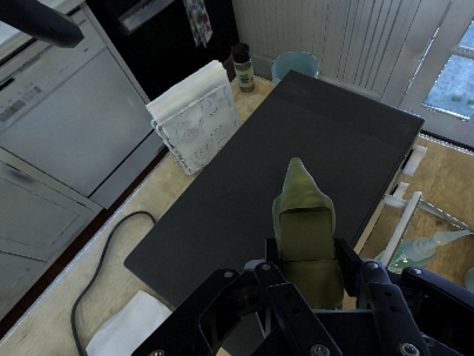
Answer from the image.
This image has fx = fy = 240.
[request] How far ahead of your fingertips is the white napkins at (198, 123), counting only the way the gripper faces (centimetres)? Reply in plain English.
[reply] The axial distance from the jaws to the white napkins at (198, 123) is 34.3 cm.
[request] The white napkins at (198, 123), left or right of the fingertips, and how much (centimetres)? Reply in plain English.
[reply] Relative to the jaws, the side-to-side position of the white napkins at (198, 123) is 14.7 cm to the left.
